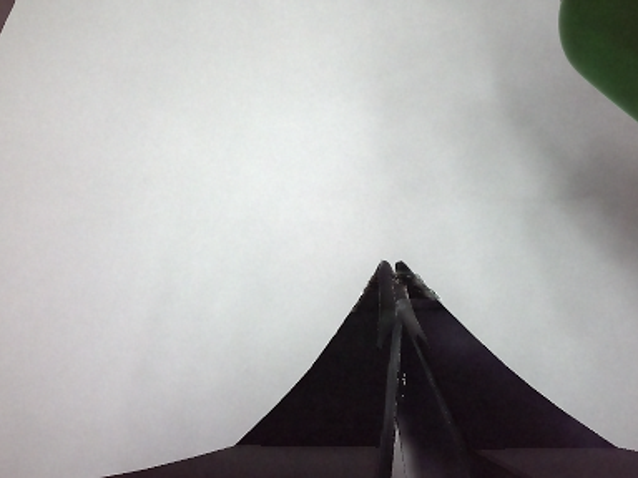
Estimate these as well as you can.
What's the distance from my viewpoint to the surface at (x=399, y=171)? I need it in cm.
19.7 cm.
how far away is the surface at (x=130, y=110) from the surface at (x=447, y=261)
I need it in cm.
13.6 cm.
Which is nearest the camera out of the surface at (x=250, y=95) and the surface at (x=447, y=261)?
The surface at (x=447, y=261).
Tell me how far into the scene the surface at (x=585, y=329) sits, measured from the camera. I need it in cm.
16.0 cm.
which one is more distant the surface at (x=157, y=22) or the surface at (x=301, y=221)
The surface at (x=157, y=22).
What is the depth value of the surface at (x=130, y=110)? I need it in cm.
21.8 cm.
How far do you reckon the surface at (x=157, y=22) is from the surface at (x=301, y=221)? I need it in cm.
13.0 cm.
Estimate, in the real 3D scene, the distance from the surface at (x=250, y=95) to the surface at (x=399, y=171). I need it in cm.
7.0 cm.
